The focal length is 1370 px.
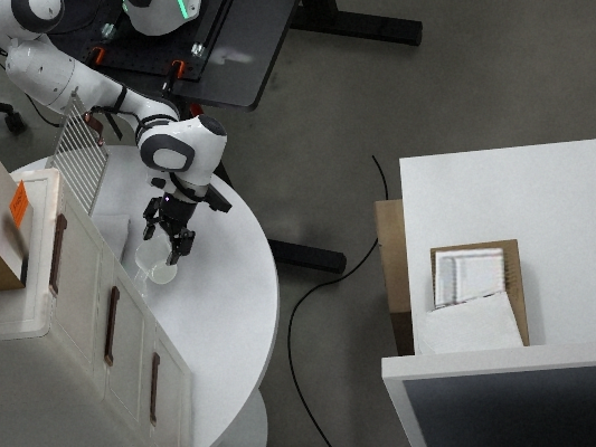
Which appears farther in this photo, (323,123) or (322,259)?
(323,123)

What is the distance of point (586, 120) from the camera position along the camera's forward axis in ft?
12.859

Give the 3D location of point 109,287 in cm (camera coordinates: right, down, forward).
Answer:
(-33.5, 11.4, 242.7)

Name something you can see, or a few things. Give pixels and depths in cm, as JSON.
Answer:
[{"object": "clear jug", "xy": [152, 253], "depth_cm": 305.6}, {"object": "office chair", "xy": [11, 125], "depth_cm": 428.6}]

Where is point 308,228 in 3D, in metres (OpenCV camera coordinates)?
(0.029, 0.014, 3.927)

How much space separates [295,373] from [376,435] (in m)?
0.289

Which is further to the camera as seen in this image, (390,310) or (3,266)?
(390,310)

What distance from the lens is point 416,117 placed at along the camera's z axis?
13.259 ft

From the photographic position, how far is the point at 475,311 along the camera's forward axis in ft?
9.004

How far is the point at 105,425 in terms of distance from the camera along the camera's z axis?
7.939 feet

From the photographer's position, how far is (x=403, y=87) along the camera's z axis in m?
4.105

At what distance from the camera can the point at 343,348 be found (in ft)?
12.192

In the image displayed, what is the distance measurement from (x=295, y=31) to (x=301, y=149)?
0.443 m

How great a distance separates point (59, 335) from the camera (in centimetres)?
215.4

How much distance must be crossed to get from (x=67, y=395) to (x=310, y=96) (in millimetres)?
2018

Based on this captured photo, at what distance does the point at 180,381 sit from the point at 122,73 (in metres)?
0.734

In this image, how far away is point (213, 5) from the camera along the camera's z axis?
3.098 metres

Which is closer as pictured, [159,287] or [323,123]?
[159,287]
